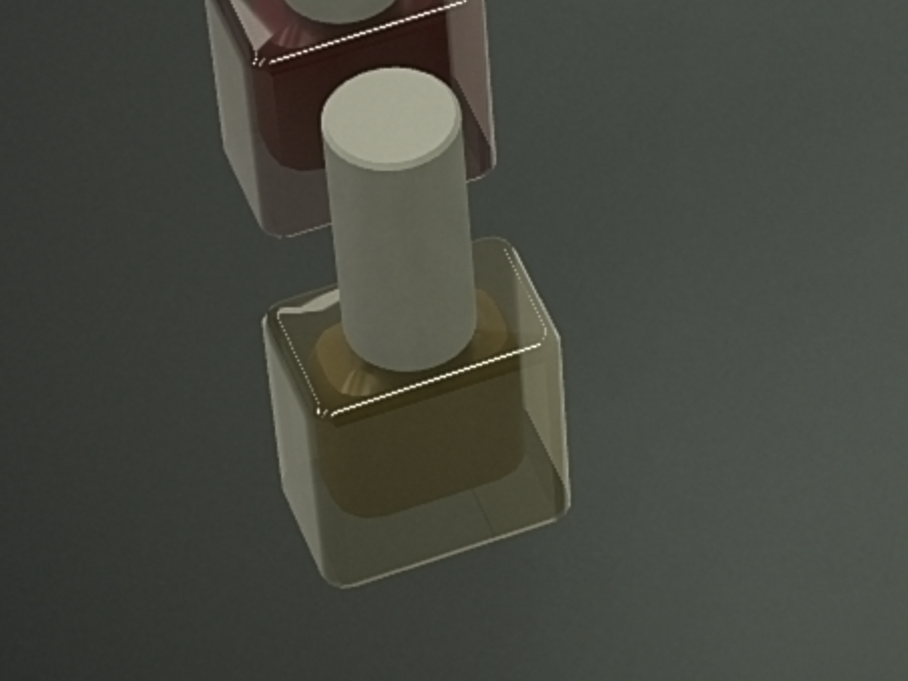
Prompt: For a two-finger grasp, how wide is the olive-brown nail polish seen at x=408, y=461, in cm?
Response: It measures about 3.2 centimetres.

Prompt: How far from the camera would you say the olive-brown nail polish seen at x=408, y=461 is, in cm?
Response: About 63.7 centimetres from the camera.

